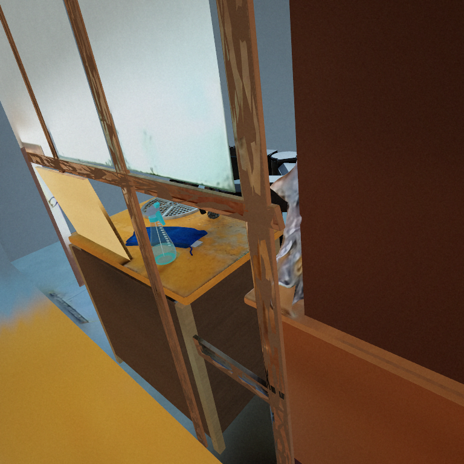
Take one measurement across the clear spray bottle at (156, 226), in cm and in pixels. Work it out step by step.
Physical span ≈ 18.6 cm
Edge pixels: (151, 205), (167, 263)
Span in the image = √((167 - 151)² + (263 - 205)²) = 60 px
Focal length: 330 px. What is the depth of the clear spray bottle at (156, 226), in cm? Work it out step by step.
Distance = focal length × physical span / span in the image = 330 × 18.6 / 60 = 102.3 cm
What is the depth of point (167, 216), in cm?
132.4
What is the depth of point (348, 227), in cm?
48.6
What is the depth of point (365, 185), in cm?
44.1
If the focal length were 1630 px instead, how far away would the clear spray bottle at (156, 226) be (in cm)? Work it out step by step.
Distance = focal length × physical span / span in the image = 1630 × 18.6 / 60 = 505.3 cm
